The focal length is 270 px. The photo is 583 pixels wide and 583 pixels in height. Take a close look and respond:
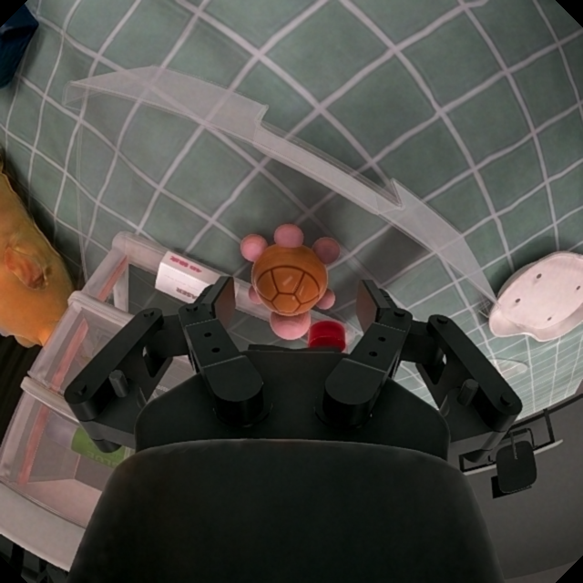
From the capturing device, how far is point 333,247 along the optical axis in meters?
0.146

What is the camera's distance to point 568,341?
22.6 centimetres

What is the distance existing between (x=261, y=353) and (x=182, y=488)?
6.2 cm

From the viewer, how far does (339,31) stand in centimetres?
7.8

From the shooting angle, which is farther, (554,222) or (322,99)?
(554,222)

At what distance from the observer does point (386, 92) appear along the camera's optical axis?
98mm

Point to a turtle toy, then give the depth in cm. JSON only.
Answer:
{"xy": [283, 281], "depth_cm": 14.4}

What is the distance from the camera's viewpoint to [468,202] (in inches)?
5.24

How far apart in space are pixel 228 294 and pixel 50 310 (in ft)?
0.535

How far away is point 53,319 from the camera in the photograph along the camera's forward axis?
16.4 centimetres

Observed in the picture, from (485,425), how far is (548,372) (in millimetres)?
445

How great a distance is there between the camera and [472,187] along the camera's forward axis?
12.5 centimetres

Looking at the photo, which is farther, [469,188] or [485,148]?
[469,188]

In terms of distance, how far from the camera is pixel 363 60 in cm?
8.8

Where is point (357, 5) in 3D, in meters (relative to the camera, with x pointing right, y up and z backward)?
(0.029, 0.124, -0.068)

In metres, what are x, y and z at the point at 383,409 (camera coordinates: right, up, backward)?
(0.024, -0.030, -0.062)

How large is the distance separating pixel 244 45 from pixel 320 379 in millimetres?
135

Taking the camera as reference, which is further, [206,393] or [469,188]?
[469,188]
